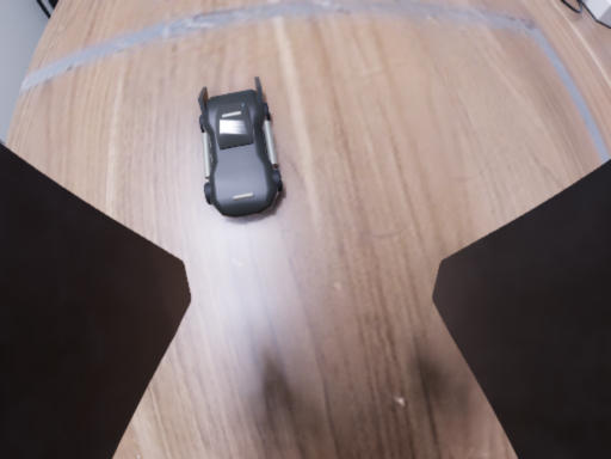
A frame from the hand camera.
At what distance from the camera does the black toy car at [241, 112] appear? Tell me briefly.
Looks like 13.8 cm.
What's the distance to pixel [431, 182] from the camera position? Tell me briefly.
That's 15.4 cm.
Estimate depth: pixel [207, 292]. Tell me briefly.
Somewhere near 13.6 cm.
Tell me how far it is between pixel [431, 182] and pixel [295, 435]. Tell me briefly.
Best guess: 14.1 cm.
Depth of pixel [65, 89] from the viewer? Tell me briefly.
I'd say 16.3 cm.
Which is the more distant of pixel [295, 435] and pixel [185, 169]? Tell me briefly.
The more distant is pixel [185, 169].
